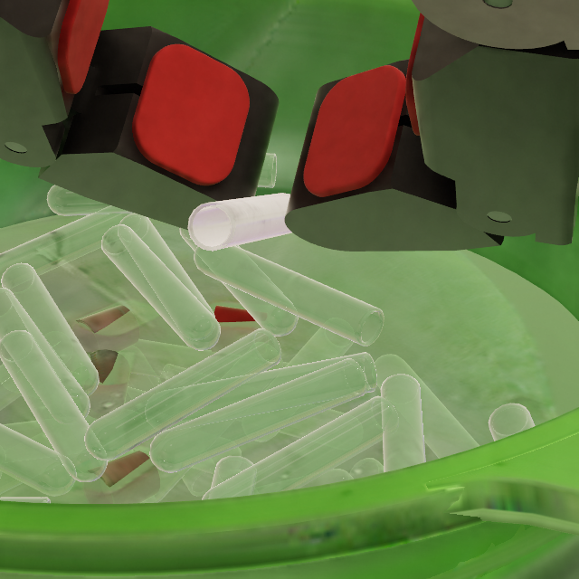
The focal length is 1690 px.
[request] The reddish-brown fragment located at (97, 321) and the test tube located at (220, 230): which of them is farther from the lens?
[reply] The reddish-brown fragment
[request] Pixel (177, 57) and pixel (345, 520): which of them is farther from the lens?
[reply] Pixel (177, 57)
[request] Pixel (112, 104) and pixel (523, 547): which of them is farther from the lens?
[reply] Pixel (112, 104)
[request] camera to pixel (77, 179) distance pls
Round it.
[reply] ~0.45 meters
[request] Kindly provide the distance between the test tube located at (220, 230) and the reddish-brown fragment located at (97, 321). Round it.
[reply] ~0.12 meters
